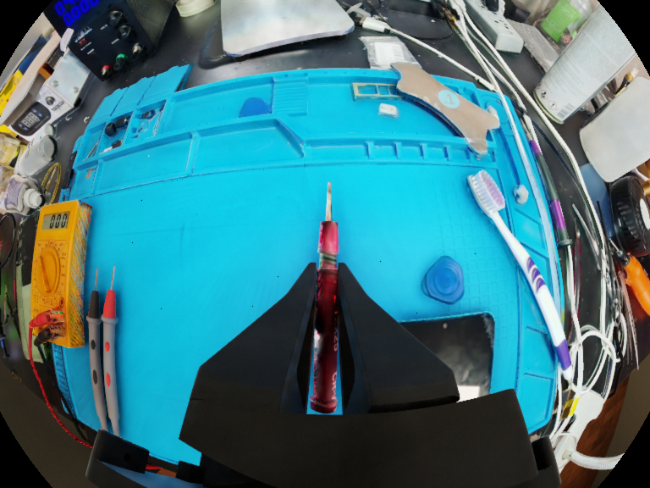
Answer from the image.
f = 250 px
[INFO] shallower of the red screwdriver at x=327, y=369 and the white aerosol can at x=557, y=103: The red screwdriver.
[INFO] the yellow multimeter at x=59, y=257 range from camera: 5 in.
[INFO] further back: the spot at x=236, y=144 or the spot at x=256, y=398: The spot at x=236, y=144.
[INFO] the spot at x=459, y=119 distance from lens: 6 in.
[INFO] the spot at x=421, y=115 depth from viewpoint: 6 in.
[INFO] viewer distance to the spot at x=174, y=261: 6 in.
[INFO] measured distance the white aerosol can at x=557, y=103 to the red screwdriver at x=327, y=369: 12 in.
